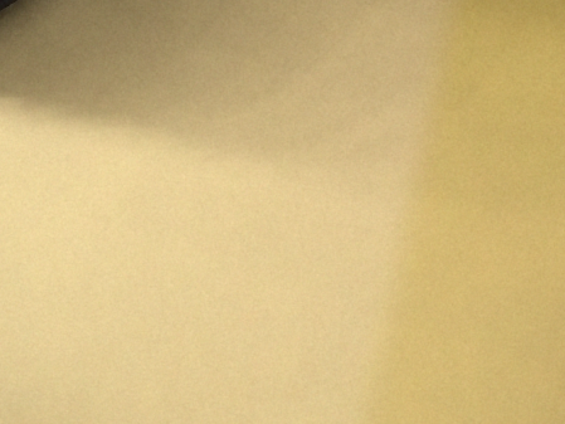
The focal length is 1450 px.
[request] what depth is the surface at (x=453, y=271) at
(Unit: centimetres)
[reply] Approx. 25.3 cm
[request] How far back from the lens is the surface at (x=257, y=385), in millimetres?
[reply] Approx. 250 mm
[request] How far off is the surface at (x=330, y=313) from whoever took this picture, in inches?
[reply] Approx. 9.9 in
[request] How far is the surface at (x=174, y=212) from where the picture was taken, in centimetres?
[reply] Approx. 25.2 cm
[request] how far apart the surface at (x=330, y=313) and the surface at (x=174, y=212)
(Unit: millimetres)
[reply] Approx. 32 mm
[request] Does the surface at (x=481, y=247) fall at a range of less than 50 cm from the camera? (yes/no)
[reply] Yes
